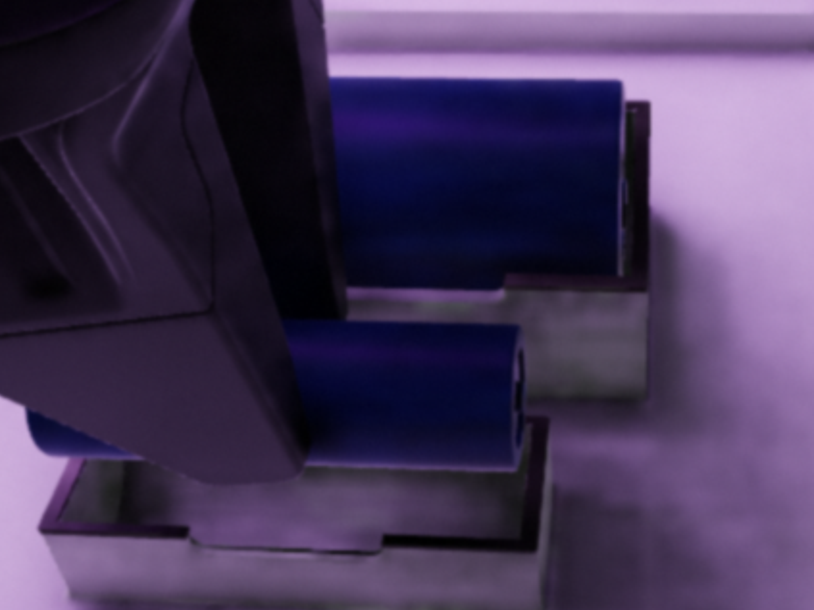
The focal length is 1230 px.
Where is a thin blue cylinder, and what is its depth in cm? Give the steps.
Pixel: (451, 416)
Edges: (401, 467), (404, 321)
Apparent size = √((404 − 401)² + (467 − 321)²) = 146 px
Actual size ≈ 1.5 cm
Distance from the camera = focal length × actual size / apparent size = 1230 × 1.5 / 146 = 12.6 cm
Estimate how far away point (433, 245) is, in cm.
15.1
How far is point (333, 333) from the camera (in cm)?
12.6
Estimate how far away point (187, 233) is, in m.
0.088
